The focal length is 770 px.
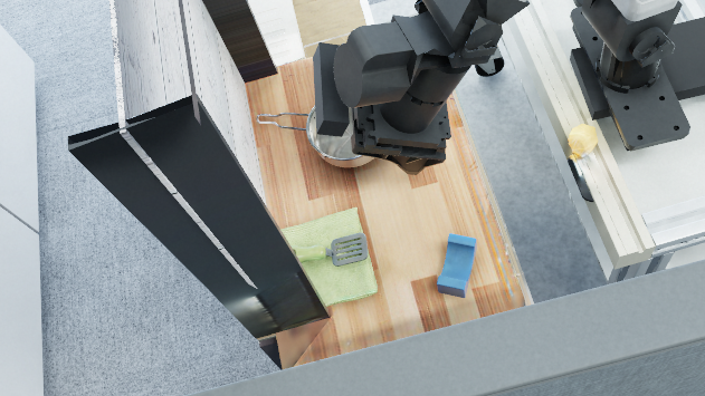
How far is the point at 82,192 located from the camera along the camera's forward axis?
1646mm

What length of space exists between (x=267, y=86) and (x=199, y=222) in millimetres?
427

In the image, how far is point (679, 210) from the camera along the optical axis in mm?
834

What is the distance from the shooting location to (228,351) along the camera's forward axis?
143.7cm

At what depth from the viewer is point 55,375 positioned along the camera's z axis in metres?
1.474

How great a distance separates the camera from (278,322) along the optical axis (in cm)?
82.2

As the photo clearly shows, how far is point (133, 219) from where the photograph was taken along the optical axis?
1.596 m

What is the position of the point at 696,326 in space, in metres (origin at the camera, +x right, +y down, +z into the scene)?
(0.243, 0.091, 0.543)

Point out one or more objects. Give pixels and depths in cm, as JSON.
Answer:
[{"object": "spatula", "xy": [312, 251], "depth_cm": 85.3}, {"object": "blue block", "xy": [447, 283], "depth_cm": 80.6}]

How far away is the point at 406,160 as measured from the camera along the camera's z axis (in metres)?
0.835

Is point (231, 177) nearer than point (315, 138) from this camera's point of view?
Yes

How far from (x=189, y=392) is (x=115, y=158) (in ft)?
3.304

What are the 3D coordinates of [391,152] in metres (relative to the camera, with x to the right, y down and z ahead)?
(0.040, -0.046, 0.780)

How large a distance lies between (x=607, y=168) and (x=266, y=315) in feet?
1.362

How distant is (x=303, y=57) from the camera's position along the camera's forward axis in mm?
1001

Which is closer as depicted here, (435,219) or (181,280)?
(435,219)

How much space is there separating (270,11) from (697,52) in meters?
0.540

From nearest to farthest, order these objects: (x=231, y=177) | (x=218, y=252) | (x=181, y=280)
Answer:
(x=231, y=177) < (x=218, y=252) < (x=181, y=280)
